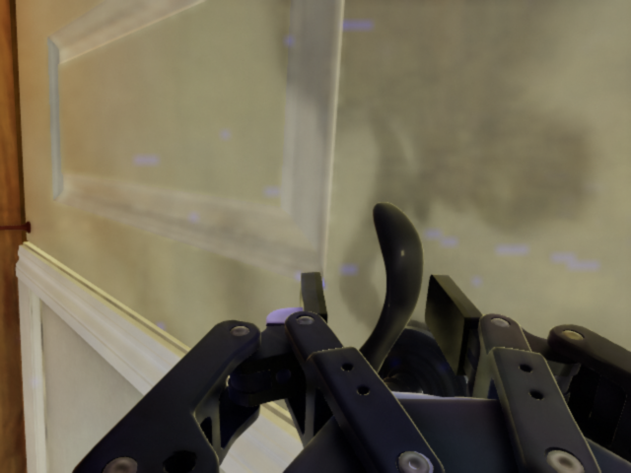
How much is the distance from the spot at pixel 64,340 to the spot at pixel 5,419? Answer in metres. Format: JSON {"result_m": 0.379}
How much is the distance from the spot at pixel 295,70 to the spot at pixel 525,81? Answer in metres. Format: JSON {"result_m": 0.153}
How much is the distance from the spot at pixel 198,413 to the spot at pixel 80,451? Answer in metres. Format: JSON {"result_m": 0.750}
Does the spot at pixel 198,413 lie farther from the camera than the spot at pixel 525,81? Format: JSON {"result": false}
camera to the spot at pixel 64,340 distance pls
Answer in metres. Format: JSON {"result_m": 0.690}
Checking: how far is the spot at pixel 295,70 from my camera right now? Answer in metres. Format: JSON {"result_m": 0.283}
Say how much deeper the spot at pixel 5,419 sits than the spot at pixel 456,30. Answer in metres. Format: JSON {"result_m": 0.687}
